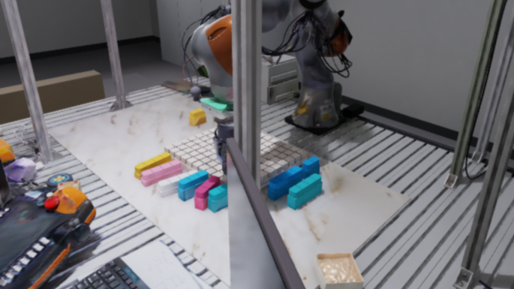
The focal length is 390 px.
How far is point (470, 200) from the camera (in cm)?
120.6
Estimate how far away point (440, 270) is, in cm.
93.7
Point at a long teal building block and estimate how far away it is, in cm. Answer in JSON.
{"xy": [302, 189], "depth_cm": 111.9}
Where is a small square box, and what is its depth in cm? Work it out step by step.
Position in the image: (333, 269)
Endpoints: (316, 275), (360, 273)
Span in the image = √((360 − 316)² + (275 − 273)²) = 44 px
Actual span ≈ 9.7 cm
Depth = focal length × actual span ÷ span in the image = 390 × 9.7 ÷ 44 = 86.0 cm
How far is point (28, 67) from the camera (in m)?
1.18
